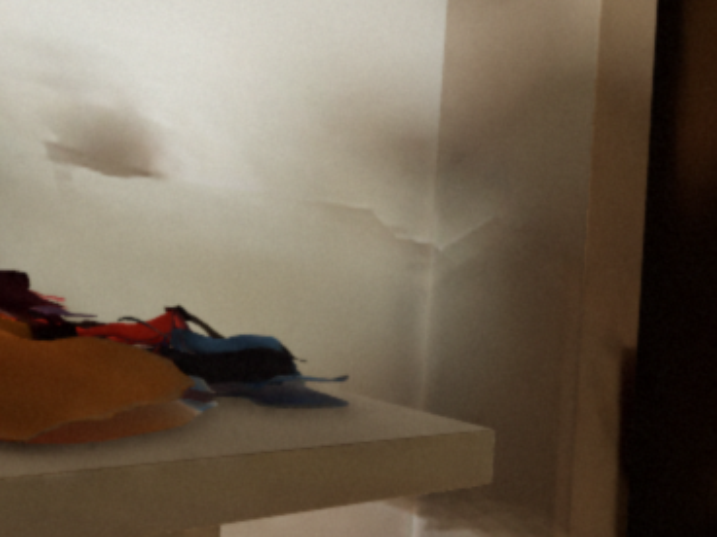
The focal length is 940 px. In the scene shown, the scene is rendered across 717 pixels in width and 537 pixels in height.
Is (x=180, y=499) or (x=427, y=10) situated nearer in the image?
(x=180, y=499)

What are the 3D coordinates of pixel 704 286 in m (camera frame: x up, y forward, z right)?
(-0.029, 1.499, 0.553)

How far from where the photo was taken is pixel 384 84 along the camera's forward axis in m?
1.145

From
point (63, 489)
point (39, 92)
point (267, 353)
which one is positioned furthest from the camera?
point (39, 92)

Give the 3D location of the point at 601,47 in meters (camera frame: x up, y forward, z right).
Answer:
(0.242, 1.012, 0.265)

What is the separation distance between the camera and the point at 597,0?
1.011 metres

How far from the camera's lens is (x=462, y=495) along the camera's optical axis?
1145mm

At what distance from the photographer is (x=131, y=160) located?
37.35 inches

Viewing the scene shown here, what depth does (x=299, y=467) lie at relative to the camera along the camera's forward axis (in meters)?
0.259

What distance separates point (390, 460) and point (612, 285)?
813 mm

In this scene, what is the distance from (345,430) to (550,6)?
0.879 m

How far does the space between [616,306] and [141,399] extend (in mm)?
859

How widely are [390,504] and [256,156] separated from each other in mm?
473

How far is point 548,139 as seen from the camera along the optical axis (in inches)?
41.67

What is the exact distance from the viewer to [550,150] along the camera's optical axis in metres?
1.056

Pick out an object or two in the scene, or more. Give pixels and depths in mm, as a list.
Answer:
- mustard fabric scrap (26,403): 256 mm

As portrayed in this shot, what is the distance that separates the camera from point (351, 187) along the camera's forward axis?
44.21 inches

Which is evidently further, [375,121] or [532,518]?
[375,121]
